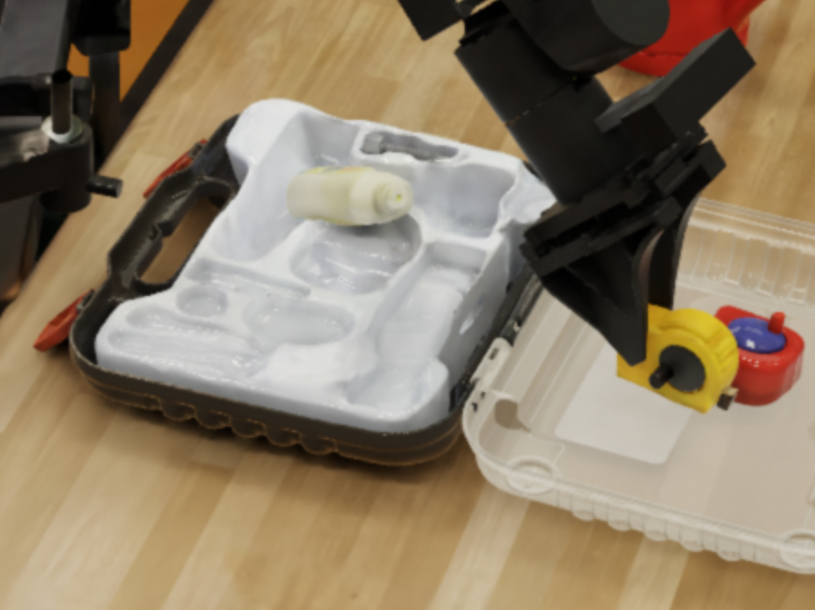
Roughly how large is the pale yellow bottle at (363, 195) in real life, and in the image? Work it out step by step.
Physical size ≈ 7.8 cm
Edge pixels: (286, 195), (413, 195)
Size in pixels = 413 - 286 = 127 px
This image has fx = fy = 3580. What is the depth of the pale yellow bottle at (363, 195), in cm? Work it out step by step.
Distance from the camera = focal length * physical size / size in pixels = 3580 * 7.8 / 127 = 219.9 cm
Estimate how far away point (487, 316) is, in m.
2.091
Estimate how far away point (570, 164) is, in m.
1.946
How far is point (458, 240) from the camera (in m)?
2.090
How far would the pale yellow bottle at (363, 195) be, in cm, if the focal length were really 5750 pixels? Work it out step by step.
Distance from the camera = focal length * physical size / size in pixels = 5750 * 7.8 / 127 = 353.1 cm
